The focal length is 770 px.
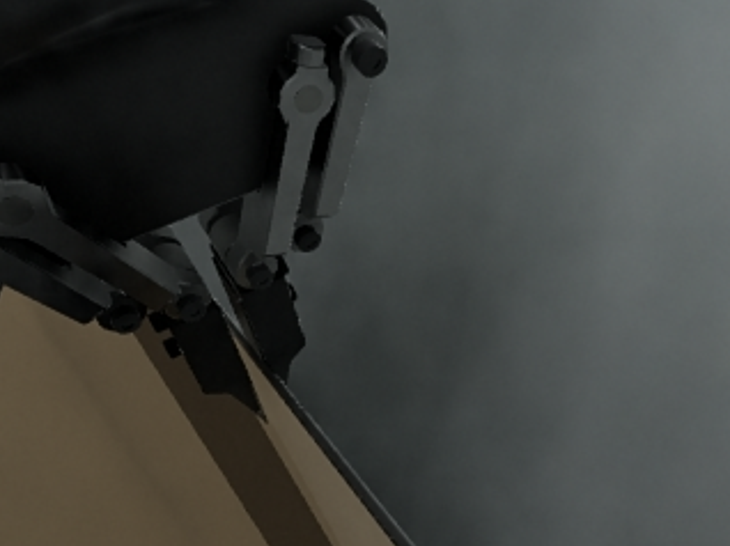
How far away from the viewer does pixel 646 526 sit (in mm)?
273

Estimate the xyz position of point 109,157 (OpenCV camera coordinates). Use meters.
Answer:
(-0.043, -0.019, 0.145)

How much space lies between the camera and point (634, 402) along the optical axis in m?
0.256

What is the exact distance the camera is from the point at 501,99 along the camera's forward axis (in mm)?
244

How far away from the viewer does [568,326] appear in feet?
0.856

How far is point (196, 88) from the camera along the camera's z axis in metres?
0.143

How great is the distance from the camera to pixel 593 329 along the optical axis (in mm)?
255

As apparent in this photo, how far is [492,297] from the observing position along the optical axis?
276 millimetres

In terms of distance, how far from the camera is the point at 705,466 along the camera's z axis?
0.813 ft

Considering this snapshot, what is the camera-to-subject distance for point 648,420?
0.255m
